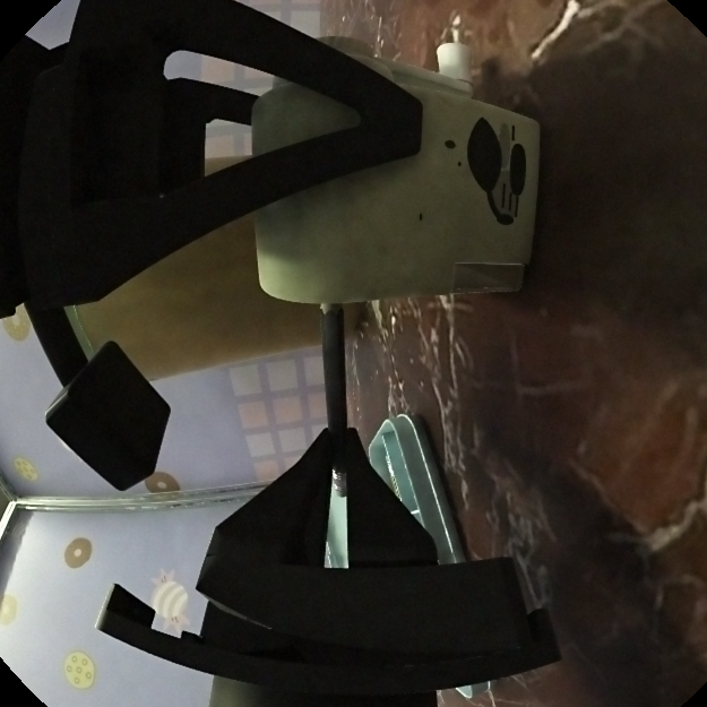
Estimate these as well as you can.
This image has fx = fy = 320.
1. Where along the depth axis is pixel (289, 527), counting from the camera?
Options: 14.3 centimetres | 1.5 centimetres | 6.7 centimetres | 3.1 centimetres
6.7 centimetres
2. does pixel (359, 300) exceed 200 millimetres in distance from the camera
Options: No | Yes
No
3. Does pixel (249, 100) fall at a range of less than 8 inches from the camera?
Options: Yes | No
Yes
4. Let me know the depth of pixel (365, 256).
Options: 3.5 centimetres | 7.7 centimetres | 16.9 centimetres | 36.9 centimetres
7.7 centimetres
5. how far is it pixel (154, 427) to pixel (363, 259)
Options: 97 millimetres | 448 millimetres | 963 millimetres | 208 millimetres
97 millimetres
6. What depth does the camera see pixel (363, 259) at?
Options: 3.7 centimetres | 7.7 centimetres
7.7 centimetres
